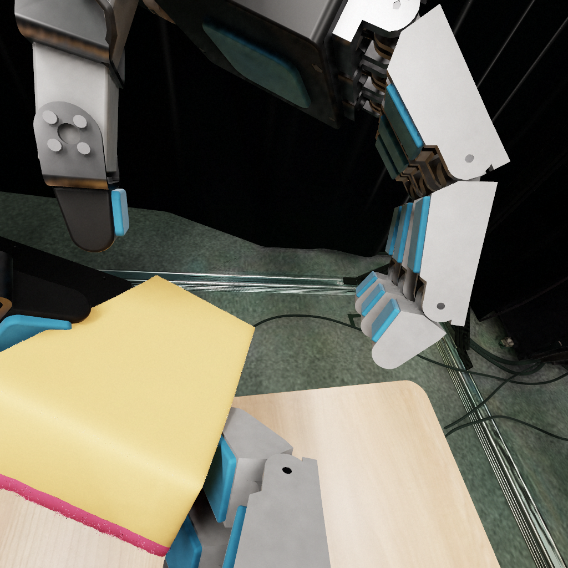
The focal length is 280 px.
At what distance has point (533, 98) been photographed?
35.17 inches

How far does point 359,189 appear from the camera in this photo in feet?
3.77

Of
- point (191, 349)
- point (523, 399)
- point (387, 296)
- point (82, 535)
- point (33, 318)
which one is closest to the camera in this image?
point (33, 318)

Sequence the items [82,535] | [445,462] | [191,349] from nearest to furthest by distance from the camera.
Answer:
1. [191,349]
2. [82,535]
3. [445,462]

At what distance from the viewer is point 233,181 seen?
114.5 centimetres

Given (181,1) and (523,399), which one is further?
(523,399)

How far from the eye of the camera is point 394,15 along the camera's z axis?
103 millimetres

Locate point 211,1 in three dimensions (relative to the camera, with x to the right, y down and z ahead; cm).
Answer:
(-3.1, -12.0, 12.0)

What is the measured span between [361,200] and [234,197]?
1.741ft

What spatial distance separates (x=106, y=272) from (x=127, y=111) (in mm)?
578

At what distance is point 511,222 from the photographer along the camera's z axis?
1.15m

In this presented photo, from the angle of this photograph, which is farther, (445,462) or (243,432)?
(445,462)

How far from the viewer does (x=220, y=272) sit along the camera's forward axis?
3.913 ft

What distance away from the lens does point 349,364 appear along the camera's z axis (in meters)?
1.06

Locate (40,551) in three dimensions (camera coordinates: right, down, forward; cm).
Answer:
(-18.7, 20.5, 21.7)

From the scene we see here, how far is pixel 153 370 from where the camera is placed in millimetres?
104

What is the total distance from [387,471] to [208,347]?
272mm

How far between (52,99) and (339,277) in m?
1.26

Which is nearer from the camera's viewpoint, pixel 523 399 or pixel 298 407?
pixel 298 407

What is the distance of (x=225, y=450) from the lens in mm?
91

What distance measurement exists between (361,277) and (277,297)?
0.38 metres

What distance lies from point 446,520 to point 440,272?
1.003 ft

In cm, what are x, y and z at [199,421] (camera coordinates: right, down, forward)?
(-2.8, 4.6, 9.4)
